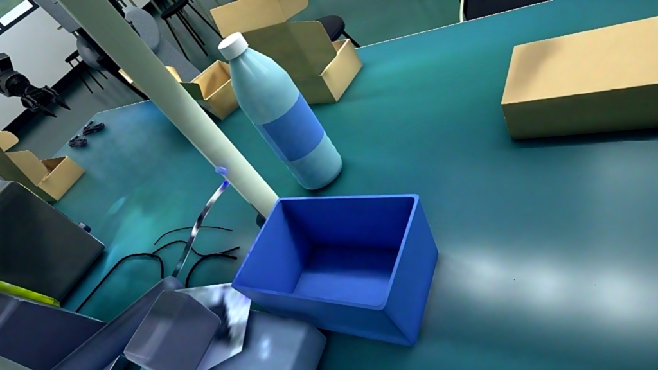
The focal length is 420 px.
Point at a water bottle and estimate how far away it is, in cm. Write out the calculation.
Position in the image: (311, 167)
Edges: (228, 36), (327, 184)
Size in pixels = sqrt((327 - 228)^2 + (184 - 36)^2) = 178 px
Real size: about 21.7 cm
Distance = focal length * real size / size in pixels = 420 * 21.7 / 178 = 51.2 cm
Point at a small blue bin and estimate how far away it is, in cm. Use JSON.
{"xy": [317, 257], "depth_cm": 48.3}
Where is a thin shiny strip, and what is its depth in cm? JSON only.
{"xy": [183, 256], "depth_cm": 54.8}
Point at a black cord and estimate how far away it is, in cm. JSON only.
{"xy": [95, 289], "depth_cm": 66.6}
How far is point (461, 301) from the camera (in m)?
0.369
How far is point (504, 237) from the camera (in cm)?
39.1
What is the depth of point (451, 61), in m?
0.629
